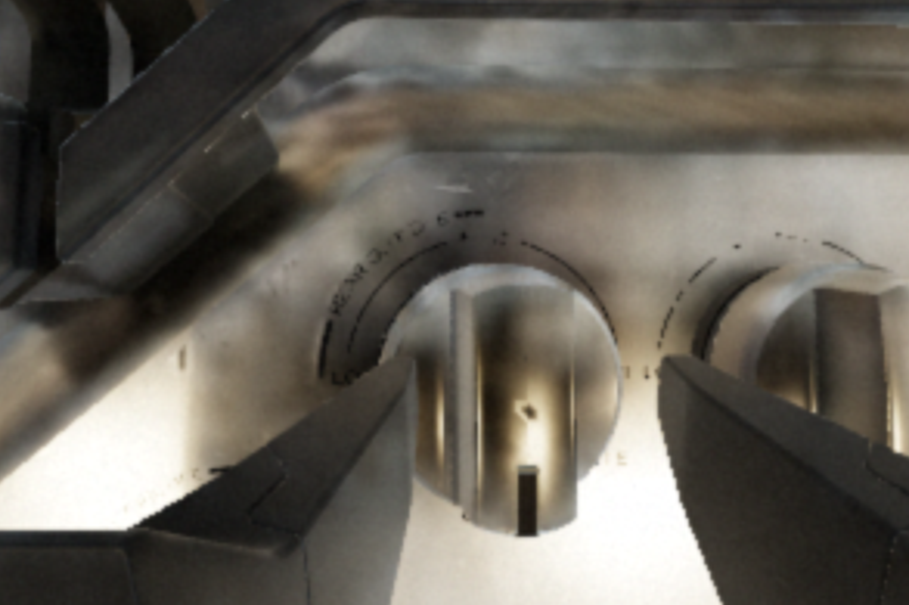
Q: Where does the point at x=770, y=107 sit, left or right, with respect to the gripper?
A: right
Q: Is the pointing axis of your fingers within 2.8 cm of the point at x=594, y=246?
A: yep
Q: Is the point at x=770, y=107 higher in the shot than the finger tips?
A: yep
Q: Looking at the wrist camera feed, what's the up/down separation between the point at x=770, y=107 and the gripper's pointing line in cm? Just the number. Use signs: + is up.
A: 3.4
